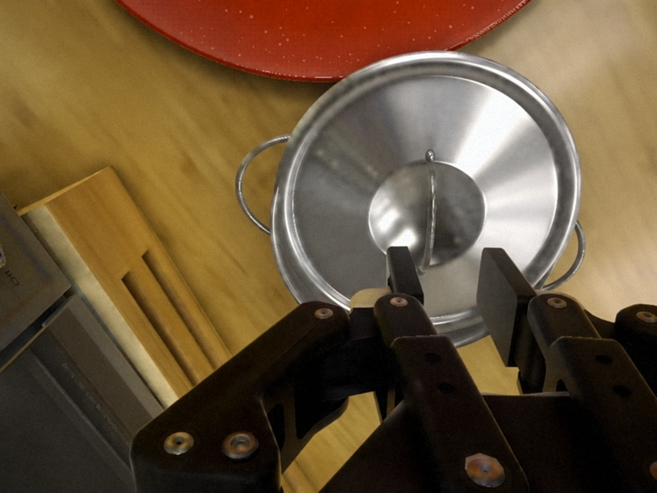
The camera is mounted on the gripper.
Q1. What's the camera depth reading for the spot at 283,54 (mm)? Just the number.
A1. 219

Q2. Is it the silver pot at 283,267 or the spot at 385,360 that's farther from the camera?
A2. silver pot at 283,267

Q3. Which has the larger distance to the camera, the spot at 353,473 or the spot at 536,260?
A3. spot at 536,260

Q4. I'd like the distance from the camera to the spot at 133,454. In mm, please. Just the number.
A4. 81

